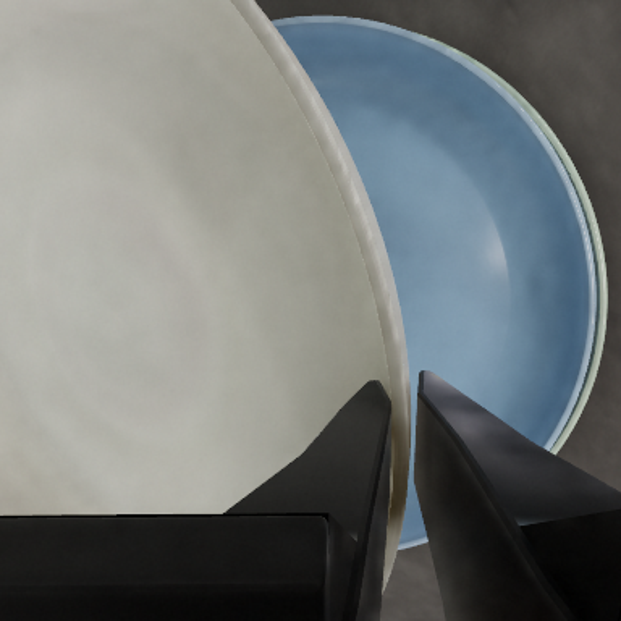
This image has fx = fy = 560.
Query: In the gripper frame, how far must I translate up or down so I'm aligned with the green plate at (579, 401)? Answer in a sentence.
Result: The TCP, moving up or down in gripper coordinates to center on the green plate at (579, 401), needs to go 0.04 m down.
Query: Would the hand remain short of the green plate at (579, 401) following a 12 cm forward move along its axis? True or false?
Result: false
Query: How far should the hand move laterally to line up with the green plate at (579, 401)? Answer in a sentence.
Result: The lateral shift required before the jaws line up with the green plate at (579, 401) is 0.07 m to the right.
